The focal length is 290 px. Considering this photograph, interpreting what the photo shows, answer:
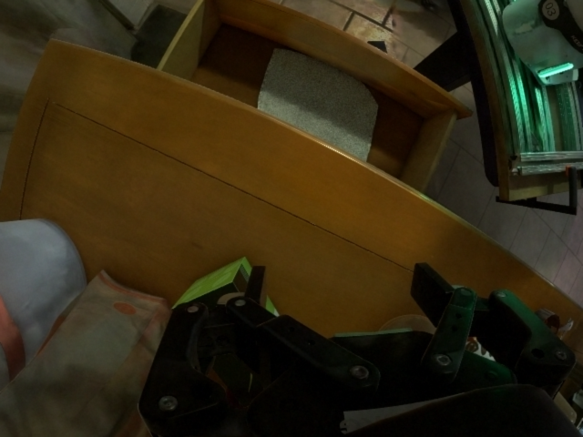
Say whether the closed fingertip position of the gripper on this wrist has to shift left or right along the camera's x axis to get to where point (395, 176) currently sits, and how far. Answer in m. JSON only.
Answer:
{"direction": "right", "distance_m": 0.183}

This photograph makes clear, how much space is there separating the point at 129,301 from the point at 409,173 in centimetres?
49.8

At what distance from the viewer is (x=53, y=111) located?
280 mm

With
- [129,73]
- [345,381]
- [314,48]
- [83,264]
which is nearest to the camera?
[345,381]

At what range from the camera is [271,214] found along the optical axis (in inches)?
12.09

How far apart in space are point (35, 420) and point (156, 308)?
185 millimetres

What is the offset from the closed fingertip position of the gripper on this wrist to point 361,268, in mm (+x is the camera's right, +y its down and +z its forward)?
(51, 25, 149)

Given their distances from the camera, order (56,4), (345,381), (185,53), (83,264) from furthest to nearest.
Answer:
(56,4) → (185,53) → (83,264) → (345,381)

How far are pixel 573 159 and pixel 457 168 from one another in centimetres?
83.0

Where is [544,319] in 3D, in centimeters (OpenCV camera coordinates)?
(40.1, 16.0, 31.0)

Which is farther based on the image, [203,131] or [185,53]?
[185,53]

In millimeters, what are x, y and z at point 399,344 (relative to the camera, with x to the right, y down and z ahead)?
(36, 42, 86)

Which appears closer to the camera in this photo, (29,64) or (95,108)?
(95,108)

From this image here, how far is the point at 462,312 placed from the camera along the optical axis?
8.9 cm

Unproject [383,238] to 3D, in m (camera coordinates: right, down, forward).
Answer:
(0.105, 0.023, 0.314)

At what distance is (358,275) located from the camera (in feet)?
1.048

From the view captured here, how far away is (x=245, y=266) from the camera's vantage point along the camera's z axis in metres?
0.294

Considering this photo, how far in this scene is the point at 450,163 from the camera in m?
1.166

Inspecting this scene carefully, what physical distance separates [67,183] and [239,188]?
238mm

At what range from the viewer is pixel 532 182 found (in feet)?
1.333

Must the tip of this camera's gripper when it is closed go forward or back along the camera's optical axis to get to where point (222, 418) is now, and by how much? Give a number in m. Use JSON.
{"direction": "back", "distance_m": 0.107}

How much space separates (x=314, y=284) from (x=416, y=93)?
378 mm

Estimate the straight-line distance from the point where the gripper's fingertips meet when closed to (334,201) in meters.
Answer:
0.147

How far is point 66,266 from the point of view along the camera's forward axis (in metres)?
0.273

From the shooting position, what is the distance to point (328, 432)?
0.175ft

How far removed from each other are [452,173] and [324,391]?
135.1cm

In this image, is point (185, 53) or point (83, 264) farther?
point (185, 53)
